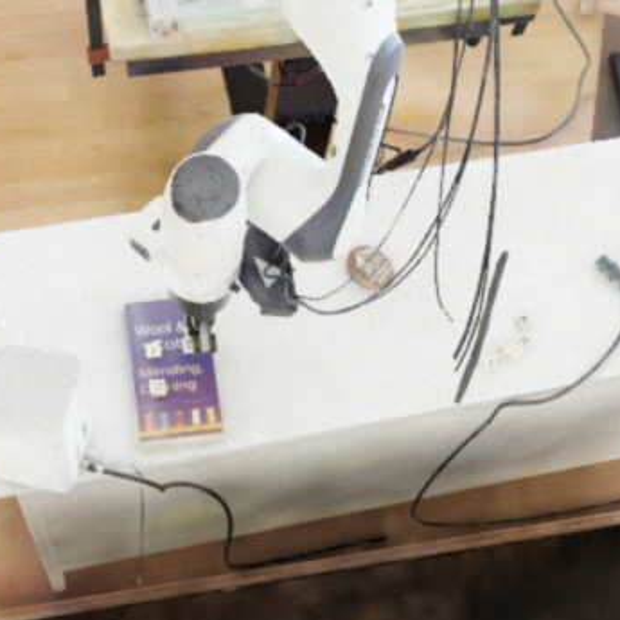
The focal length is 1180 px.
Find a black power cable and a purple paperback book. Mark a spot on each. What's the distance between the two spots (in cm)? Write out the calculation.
Black power cable: at (602, 265), depth ~ 161.9 cm
Purple paperback book: at (184, 423), depth ~ 146.5 cm
Offset in the image plane ~ 60.2 cm
Depth offset = 161.9 - 146.5 = 15.4 cm
Straight-line distance = sqrt(offset in the image plane**2 + depth offset**2) = sqrt(60.2**2 + 15.4**2) = 62.1 cm
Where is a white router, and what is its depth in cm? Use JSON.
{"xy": [51, 430], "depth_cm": 125.2}
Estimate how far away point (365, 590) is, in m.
2.085
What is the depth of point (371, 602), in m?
2.078
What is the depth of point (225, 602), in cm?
205.1
